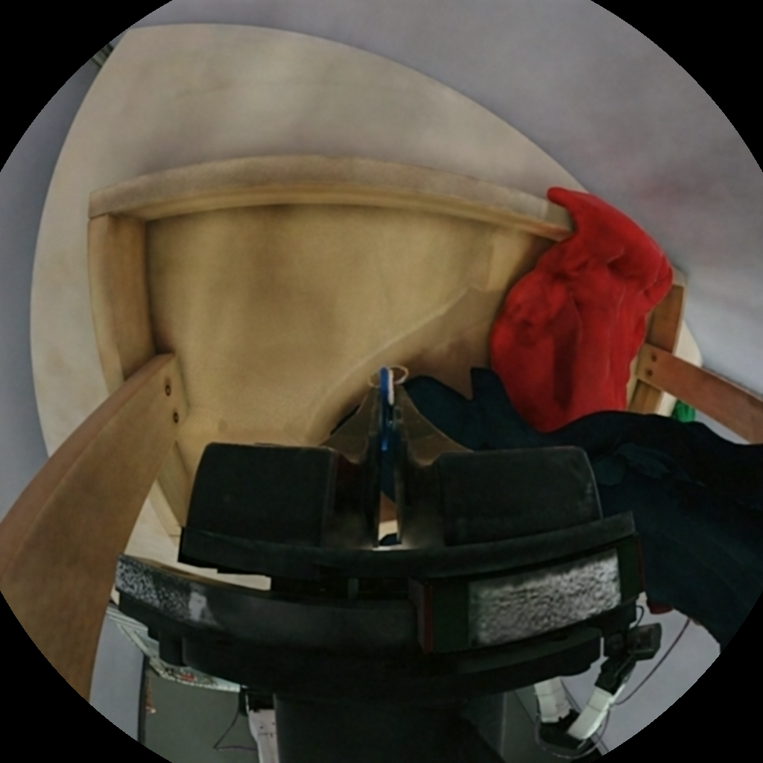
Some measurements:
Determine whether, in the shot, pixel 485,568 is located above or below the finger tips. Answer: Pixel 485,568 appears below the finger tips in the shot.
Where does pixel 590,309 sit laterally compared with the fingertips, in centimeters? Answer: Estimate: 17.2 cm to the right.
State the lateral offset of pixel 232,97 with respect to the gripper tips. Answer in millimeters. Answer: That's 103 mm to the left.
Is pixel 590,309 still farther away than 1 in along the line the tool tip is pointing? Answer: Yes
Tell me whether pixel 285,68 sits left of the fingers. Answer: Yes
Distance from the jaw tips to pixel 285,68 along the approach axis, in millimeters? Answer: Close to 166 mm.
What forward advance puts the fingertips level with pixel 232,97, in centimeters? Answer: 14.5 cm.
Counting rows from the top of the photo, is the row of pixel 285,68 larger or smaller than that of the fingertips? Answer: The row number is smaller for pixel 285,68.
